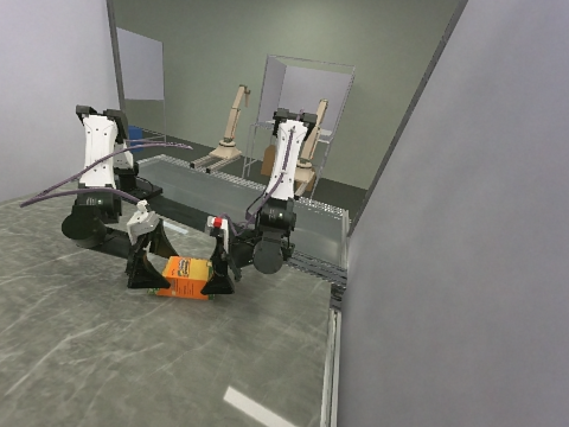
> Checking: how far is the cleaning sponge pack @ column 180, row 269 from my camera right now? Use a full sentence.
The z-distance from the camera to the cleaning sponge pack @ column 180, row 269 is 48.5 cm.
> Am I right that point column 12, row 94 is closer to the camera than point column 65, row 127, or not? Return a boolean.
true
> Depth estimate for point column 98, row 183, please. Use a full sentence.
Point column 98, row 183 is at a depth of 41.7 cm.
> Which one is deeper in the image, point column 283, row 119 or point column 453, row 227? Use a full sentence.
Depth comparison of point column 453, row 227 and point column 283, row 119: the farther is point column 283, row 119.
> How far is point column 416, row 147 from me, looking through this camera? Use a full sentence.
In this image, the depth of point column 416, row 147 is roughly 57.4 cm.
